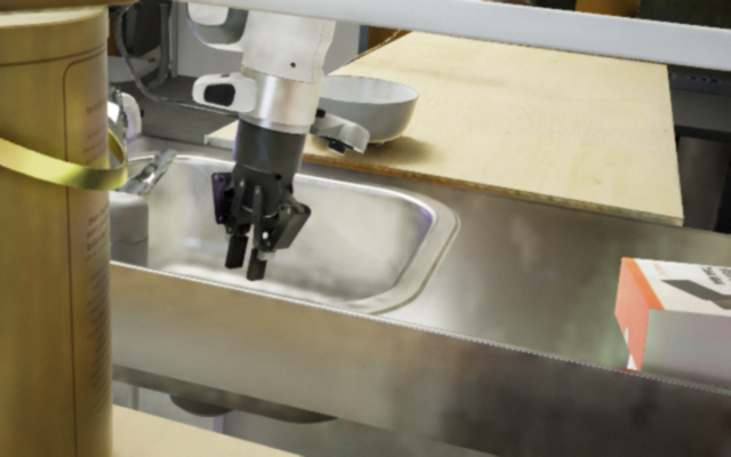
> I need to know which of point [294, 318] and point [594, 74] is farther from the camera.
Point [594, 74]
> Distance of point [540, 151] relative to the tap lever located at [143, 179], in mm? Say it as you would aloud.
Seven hundred fifty-one millimetres
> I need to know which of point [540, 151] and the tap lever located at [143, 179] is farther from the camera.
Point [540, 151]
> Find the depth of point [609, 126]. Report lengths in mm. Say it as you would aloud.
One thousand five hundred fifty-seven millimetres
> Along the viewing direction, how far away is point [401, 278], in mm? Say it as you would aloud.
Eight hundred seventy-six millimetres
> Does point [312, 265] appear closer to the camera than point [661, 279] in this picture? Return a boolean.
False
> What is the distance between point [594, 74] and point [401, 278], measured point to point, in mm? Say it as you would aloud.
One thousand two hundred ninety-nine millimetres
